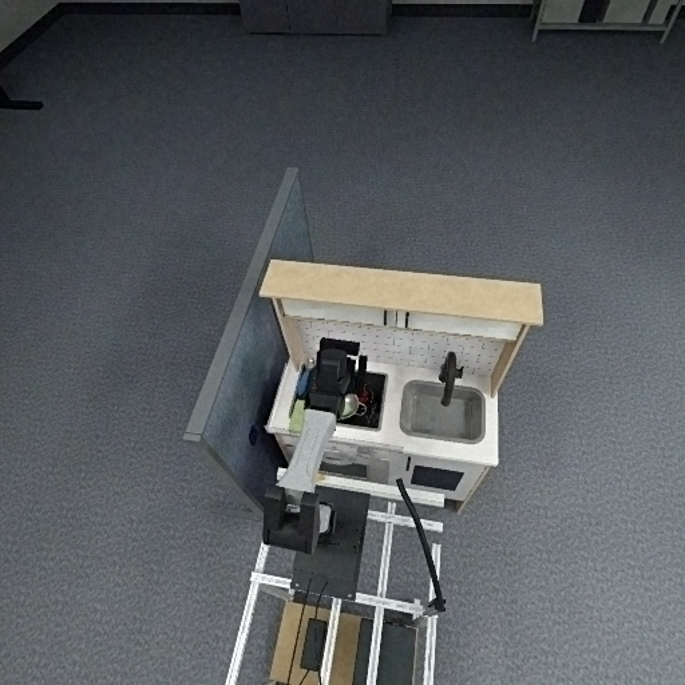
What's the distance from my viewpoint to the spot at pixel (170, 658)? (in m) Digits only.
Answer: 1.58
depth of the spot at pixel (197, 324)
(in m) Digits only.
Answer: 2.38
Check if the spot at pixel (676, 665) is closer to camera than the spot at pixel (206, 352). Yes or no?
Answer: yes
The spot at pixel (553, 260) and the spot at pixel (305, 373): which one is nearer to the camera?
Answer: spot at pixel (305, 373)
depth from camera for the spot at pixel (68, 340)
(in m) Digits only.
Answer: 2.37
